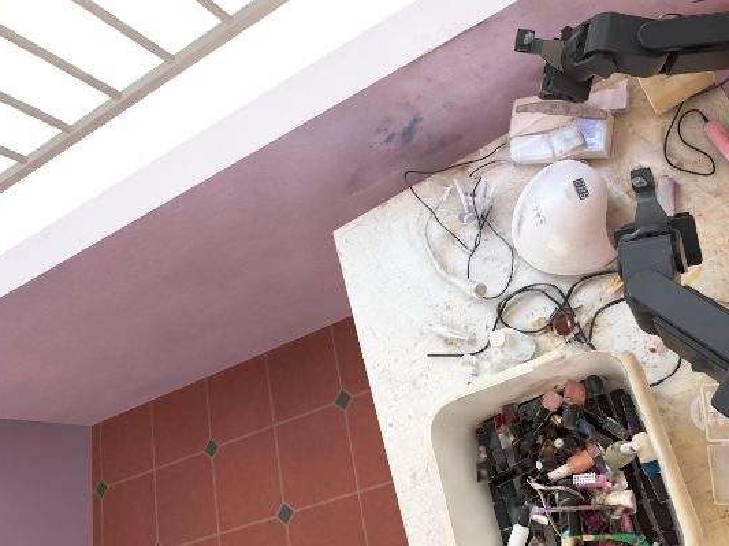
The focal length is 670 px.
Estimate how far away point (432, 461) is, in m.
1.013
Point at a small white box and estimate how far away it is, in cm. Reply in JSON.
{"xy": [568, 137], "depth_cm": 114.0}
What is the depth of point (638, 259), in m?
0.792
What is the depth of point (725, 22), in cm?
89.4
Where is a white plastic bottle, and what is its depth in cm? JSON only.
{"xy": [519, 344], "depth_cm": 105.5}
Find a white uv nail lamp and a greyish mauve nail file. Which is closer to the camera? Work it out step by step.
White uv nail lamp: pixel (555, 196), depth ≈ 106.2 cm
Greyish mauve nail file: pixel (550, 107), depth ≈ 118.5 cm
Compare the depths: 106.2 < 118.5
Answer: white uv nail lamp
